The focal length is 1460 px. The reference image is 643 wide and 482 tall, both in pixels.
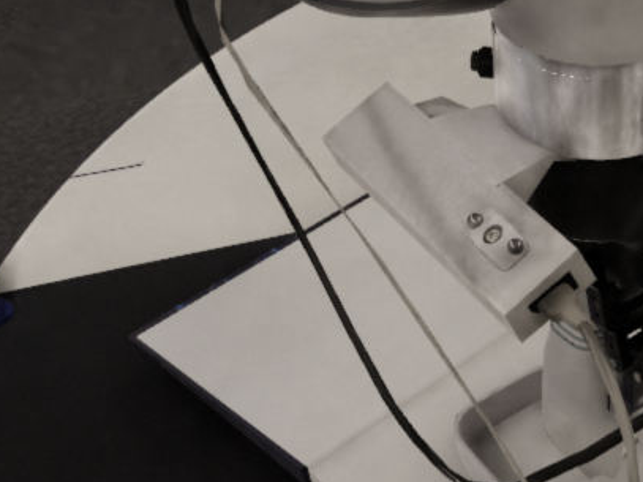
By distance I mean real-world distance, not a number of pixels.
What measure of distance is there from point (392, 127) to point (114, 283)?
475 millimetres

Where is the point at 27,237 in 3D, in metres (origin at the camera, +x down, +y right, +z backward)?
(-0.002, -0.214, -1.089)

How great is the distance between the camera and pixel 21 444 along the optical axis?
3.037ft

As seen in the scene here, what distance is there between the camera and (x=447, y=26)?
121.8cm

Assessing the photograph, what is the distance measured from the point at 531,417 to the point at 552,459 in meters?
0.030

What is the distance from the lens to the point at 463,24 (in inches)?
47.86

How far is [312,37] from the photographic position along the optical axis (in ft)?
4.060

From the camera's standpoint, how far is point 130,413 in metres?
0.930

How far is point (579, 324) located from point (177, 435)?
0.445 meters

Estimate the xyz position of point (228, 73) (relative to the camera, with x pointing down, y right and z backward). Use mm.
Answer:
(-138, -76, -1215)

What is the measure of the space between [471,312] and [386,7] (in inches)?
14.73

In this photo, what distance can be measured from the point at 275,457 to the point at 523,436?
14.2cm

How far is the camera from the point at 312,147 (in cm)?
111.8

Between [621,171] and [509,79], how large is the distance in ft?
0.194

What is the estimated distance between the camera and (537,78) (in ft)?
1.798

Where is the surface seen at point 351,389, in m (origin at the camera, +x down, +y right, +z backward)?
(0.085, 0.017, -0.840)

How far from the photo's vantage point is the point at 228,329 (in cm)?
92.4

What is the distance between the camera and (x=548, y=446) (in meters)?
0.769
